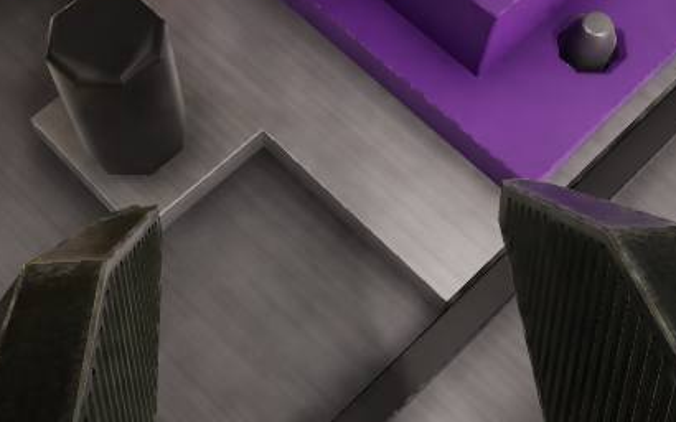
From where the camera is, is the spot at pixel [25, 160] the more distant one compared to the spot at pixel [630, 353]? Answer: yep
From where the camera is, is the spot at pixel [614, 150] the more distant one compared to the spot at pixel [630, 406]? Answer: yep
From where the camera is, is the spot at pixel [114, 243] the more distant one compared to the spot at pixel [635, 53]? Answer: nope
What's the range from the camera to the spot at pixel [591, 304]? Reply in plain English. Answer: Along the camera's viewing axis, the spot at pixel [591, 304] is 7.8 centimeters out.
